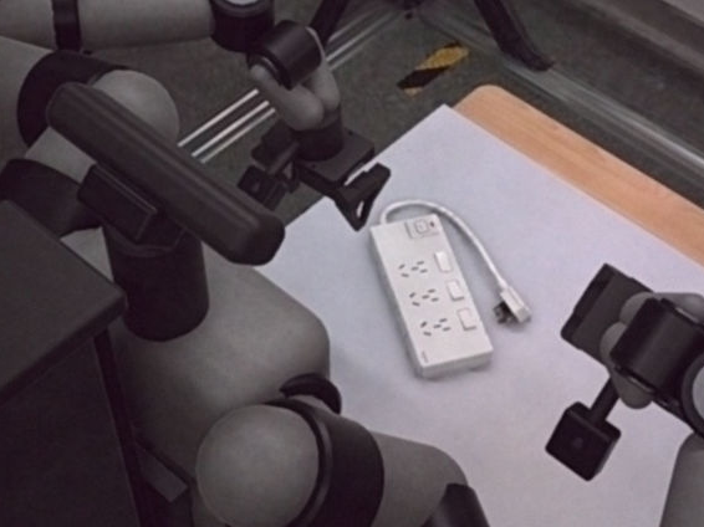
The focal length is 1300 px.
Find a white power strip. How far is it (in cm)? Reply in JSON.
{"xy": [433, 343], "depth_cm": 145.8}
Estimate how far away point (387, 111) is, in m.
2.608
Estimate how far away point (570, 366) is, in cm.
147.8
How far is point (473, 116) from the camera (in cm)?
176.0
